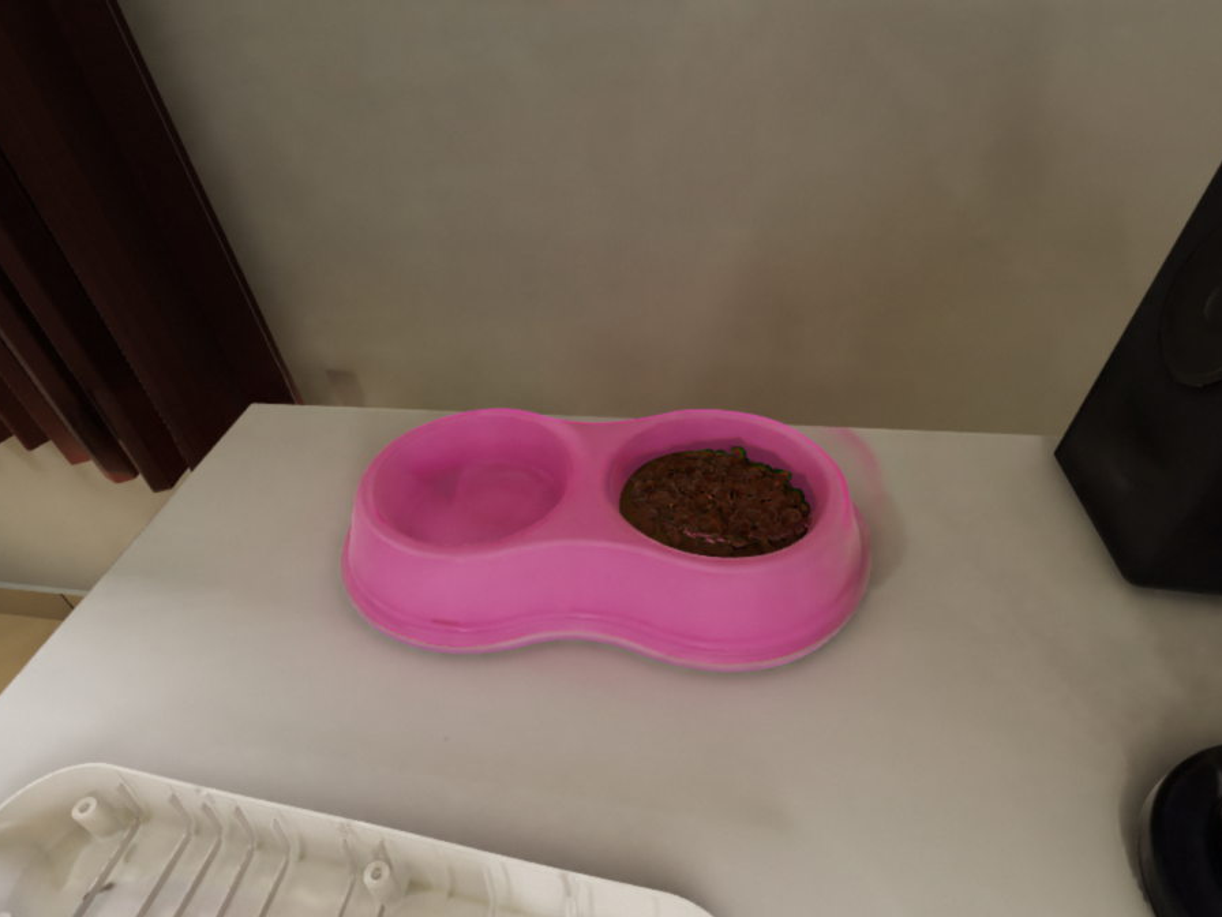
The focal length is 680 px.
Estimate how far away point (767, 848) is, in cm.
20.2
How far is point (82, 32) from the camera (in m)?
0.577
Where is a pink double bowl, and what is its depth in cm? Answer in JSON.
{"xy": [502, 543], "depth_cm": 25.2}
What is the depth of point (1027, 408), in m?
0.677
